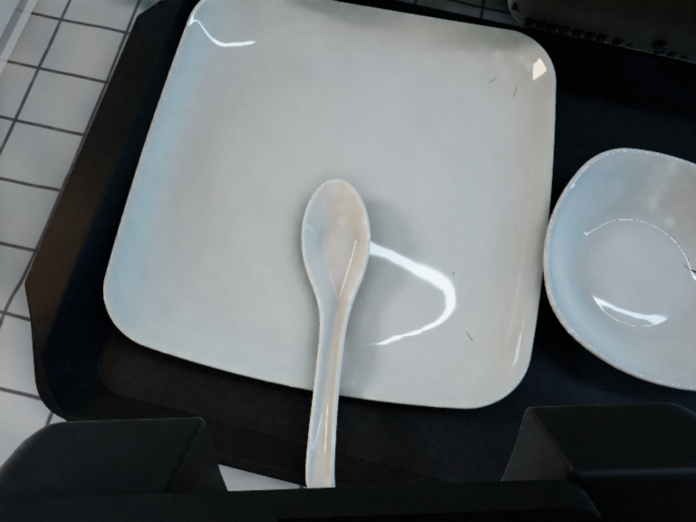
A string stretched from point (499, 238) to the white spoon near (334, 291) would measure 103 mm.
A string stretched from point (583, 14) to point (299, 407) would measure 299 mm.
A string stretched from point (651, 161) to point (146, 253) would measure 292 mm.
